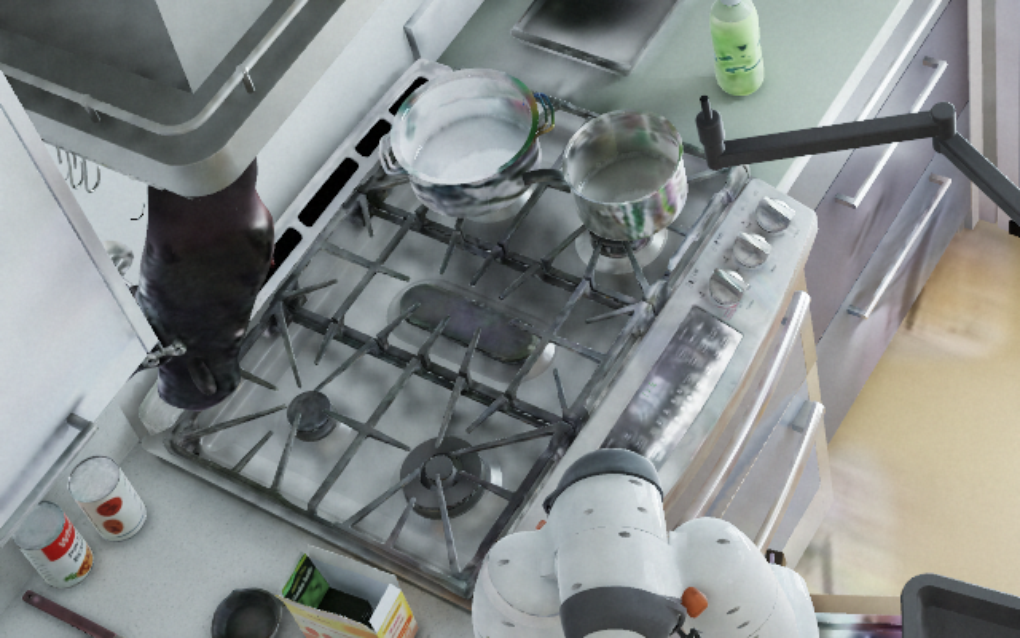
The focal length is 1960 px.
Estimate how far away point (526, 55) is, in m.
3.116
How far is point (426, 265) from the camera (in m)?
2.945
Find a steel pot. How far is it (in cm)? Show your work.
Location: (641, 189)
Edges: (578, 129), (658, 230)
Apparent size = sqrt((658 - 578)^2 + (230 - 129)^2) = 129 px
Real size ≈ 18.9 cm
Depth = focal length * real size / apparent size = 1960 * 18.9 / 129 = 287.2 cm
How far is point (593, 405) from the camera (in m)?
2.685
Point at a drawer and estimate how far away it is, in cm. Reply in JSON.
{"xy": [869, 313], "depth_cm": 336.3}
